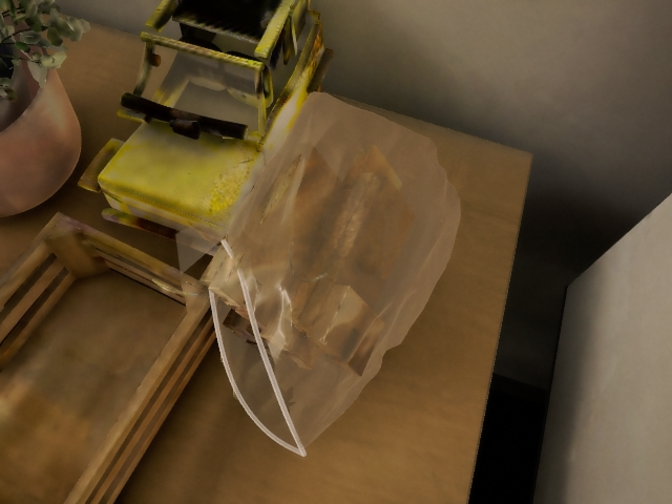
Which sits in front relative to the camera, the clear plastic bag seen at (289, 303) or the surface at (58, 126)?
the clear plastic bag seen at (289, 303)
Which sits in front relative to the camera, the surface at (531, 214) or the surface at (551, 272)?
the surface at (531, 214)
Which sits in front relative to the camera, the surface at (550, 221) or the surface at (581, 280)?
the surface at (581, 280)
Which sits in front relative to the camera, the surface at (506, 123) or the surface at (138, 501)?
the surface at (138, 501)
